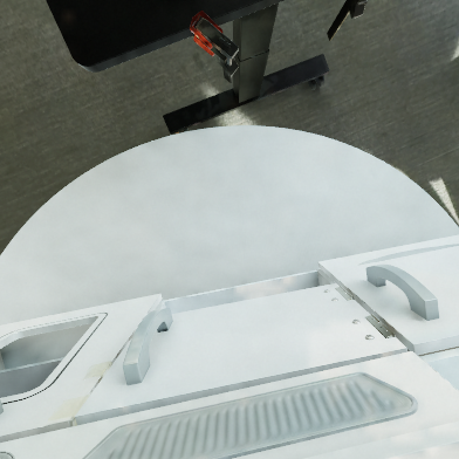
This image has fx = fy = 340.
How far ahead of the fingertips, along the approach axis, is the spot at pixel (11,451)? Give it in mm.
141
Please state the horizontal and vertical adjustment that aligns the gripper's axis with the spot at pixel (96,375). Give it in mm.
left by 141, down by 92
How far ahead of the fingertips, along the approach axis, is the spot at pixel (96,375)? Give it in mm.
215
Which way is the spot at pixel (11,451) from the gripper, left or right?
left
